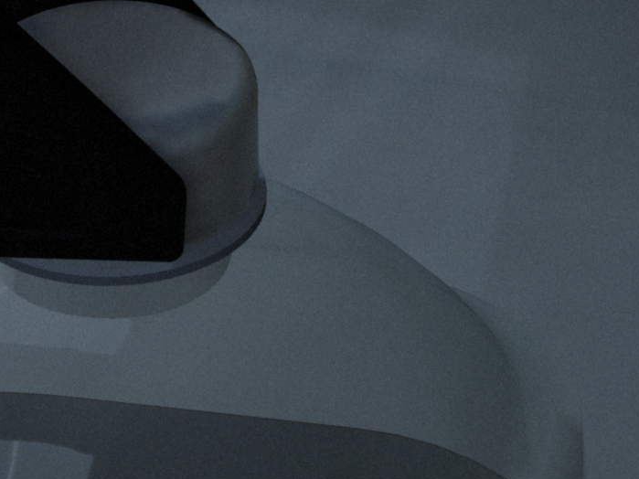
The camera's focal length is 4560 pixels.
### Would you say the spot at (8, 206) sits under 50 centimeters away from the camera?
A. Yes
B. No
B

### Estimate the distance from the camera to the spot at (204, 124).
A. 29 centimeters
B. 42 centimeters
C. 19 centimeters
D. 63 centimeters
D

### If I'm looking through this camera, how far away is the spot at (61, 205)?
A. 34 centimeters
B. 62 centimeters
B

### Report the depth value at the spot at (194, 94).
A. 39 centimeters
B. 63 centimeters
B

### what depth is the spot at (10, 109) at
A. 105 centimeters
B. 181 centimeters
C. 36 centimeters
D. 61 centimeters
D

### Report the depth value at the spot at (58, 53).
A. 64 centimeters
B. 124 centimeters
A

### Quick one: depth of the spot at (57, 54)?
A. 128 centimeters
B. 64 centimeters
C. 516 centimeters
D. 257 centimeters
B

